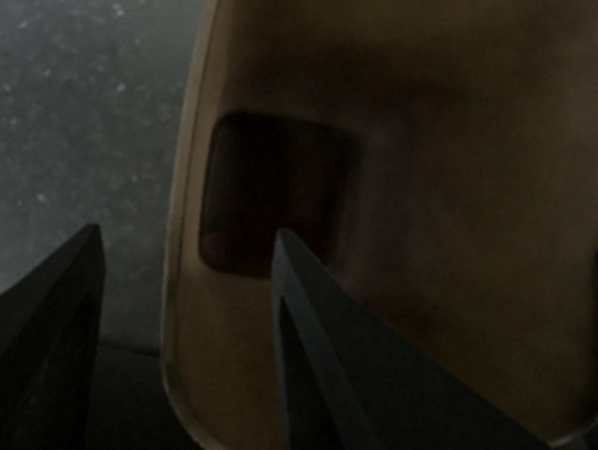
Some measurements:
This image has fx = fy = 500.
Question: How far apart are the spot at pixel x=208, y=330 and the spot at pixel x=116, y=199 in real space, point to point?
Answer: 19.9 centimetres

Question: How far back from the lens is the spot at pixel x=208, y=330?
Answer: 21.0 centimetres

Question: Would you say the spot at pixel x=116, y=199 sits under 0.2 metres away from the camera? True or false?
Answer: false

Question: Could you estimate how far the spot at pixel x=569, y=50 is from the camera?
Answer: 21.4 centimetres

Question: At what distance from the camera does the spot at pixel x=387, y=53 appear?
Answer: 26.8 centimetres

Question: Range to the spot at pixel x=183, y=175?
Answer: 12.3 centimetres

